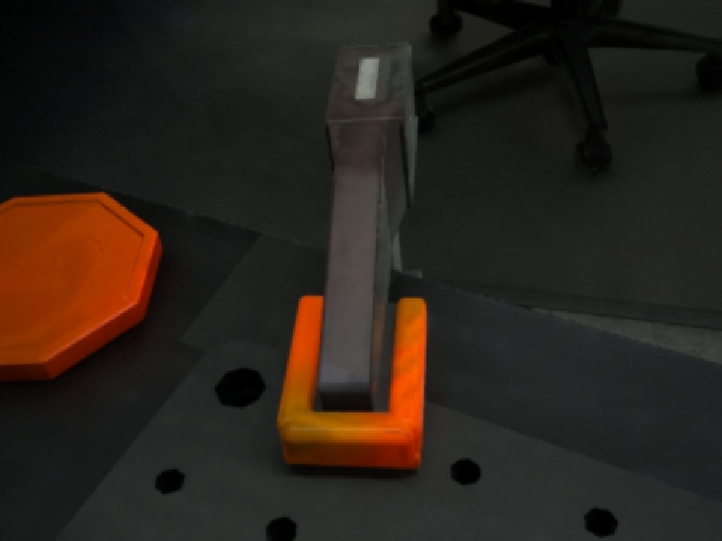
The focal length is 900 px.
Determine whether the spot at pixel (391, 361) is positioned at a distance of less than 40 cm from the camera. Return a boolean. True
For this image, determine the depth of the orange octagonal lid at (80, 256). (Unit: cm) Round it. 23
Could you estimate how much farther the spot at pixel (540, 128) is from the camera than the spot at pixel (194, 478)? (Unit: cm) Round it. 148
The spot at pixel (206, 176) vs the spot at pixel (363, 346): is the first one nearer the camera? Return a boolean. False
